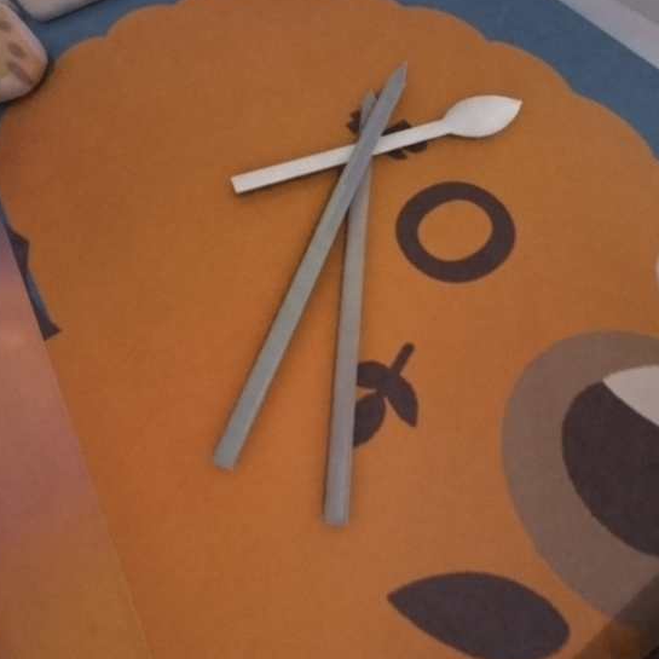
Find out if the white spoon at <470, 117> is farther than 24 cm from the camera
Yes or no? no
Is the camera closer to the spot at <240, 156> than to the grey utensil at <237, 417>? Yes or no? no
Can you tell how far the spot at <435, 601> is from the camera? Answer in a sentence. The camera is separated from the spot at <435, 601> by 8.2 cm.
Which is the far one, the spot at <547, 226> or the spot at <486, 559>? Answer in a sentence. Out of the spot at <547, 226> and the spot at <486, 559>, the one further from the camera is the spot at <547, 226>.
